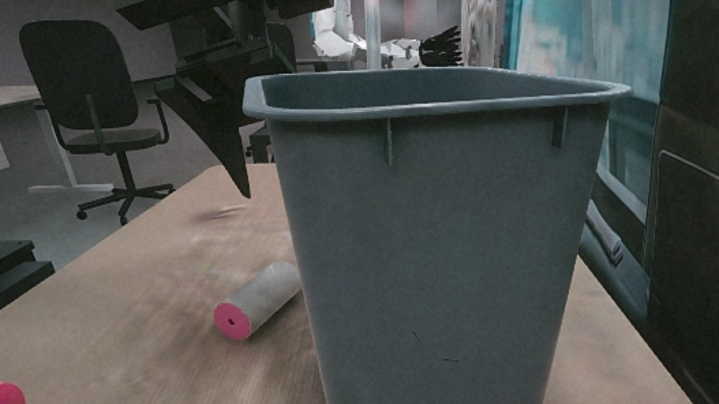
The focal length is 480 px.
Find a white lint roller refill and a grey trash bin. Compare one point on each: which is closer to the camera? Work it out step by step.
White lint roller refill: pixel (246, 314), depth ≈ 46.0 cm
Grey trash bin: pixel (409, 217), depth ≈ 23.1 cm
Comparison: 23.1 < 46.0
Closer to the camera: grey trash bin
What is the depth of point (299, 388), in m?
0.411
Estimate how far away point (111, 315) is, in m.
0.527
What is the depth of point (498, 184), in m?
0.237
